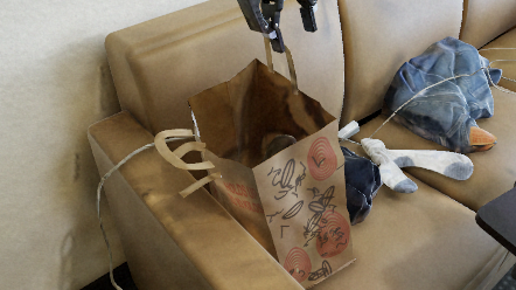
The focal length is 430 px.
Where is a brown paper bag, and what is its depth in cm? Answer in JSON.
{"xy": [307, 192], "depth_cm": 74.3}
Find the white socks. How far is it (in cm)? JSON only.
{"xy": [443, 164], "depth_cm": 114.8}
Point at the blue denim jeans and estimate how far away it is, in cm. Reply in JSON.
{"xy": [466, 97], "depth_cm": 125.5}
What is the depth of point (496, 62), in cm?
157.7
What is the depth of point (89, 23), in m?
0.892
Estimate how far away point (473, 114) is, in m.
1.223
